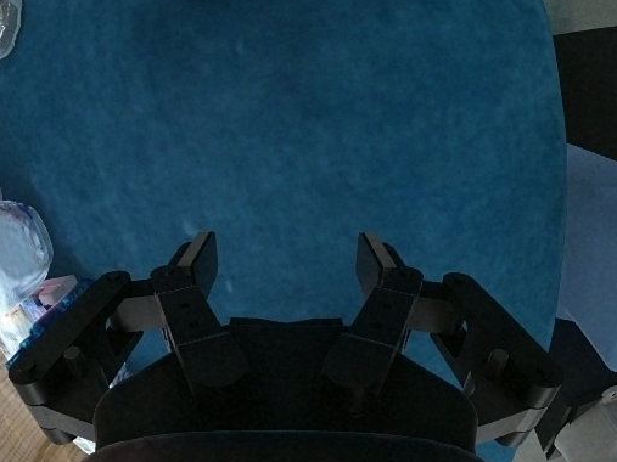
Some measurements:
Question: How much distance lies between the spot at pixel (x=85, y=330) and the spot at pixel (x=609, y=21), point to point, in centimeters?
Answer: 148.2

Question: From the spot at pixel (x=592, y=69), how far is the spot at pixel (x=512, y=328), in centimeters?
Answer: 36.7

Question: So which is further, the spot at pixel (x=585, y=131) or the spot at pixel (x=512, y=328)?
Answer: spot at pixel (x=585, y=131)

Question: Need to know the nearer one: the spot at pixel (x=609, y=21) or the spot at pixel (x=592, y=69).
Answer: spot at pixel (x=592, y=69)

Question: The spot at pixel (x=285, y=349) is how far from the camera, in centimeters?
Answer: 7.9

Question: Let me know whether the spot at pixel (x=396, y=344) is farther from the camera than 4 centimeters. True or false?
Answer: True

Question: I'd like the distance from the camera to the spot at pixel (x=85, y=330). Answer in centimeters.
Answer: 7.6

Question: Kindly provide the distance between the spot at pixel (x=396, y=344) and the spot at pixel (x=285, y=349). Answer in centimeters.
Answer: 2.6

